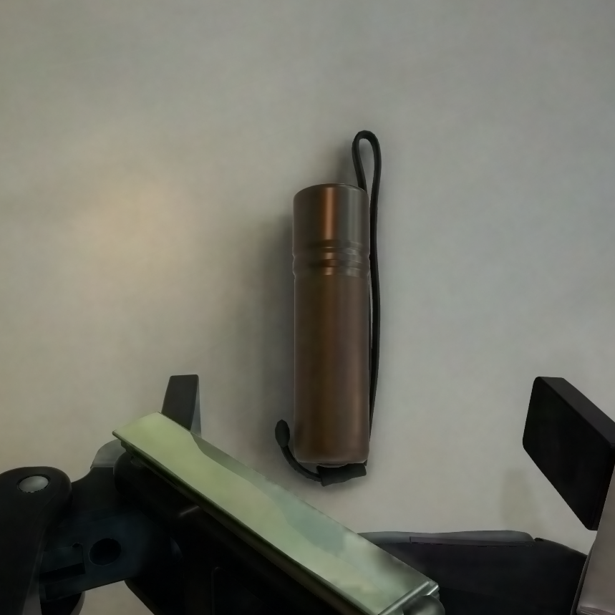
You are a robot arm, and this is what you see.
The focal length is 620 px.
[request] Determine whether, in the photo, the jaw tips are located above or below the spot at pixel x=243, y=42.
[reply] In the photo, the jaw tips are below the spot at pixel x=243, y=42.
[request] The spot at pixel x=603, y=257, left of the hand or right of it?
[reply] From what I can see, right.
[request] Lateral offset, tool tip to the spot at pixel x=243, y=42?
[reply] 3.1 cm left, roughly.
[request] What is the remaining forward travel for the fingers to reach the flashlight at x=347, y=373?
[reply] The flashlight at x=347, y=373 is 2.4 cm ahead.
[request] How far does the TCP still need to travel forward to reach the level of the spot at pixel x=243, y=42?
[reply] Something like 11.1 cm.
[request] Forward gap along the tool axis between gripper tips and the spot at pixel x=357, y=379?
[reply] Around 2.4 cm forward.
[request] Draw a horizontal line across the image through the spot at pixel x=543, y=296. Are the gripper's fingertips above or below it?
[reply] In the image, the gripper's fingertips are below the spot at pixel x=543, y=296.
